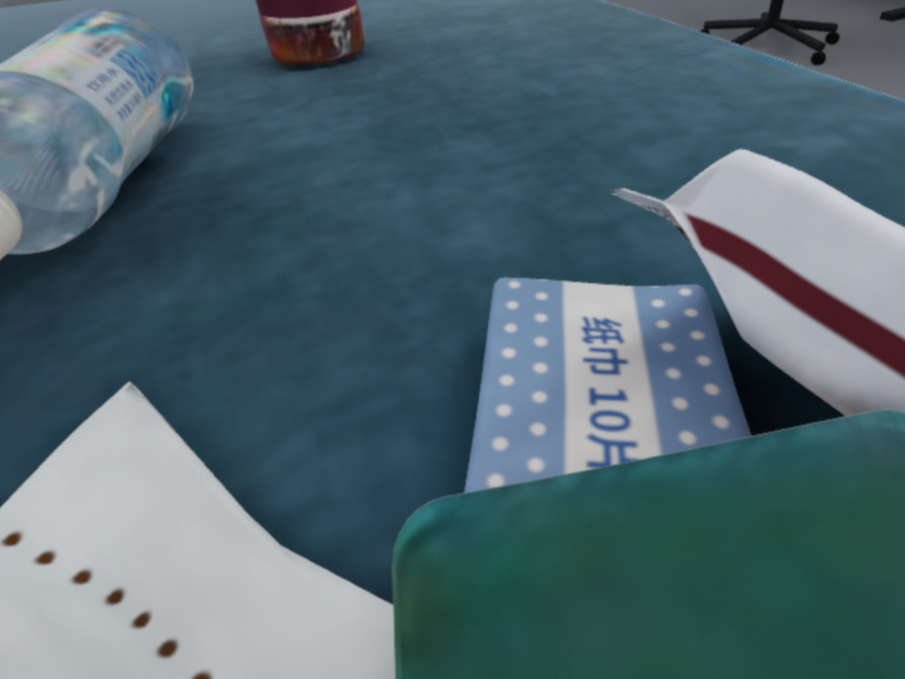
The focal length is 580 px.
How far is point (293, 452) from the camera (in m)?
0.13
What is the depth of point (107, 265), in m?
0.20
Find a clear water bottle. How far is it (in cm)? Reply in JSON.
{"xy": [54, 131], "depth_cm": 18.4}
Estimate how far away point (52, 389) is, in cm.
15.3
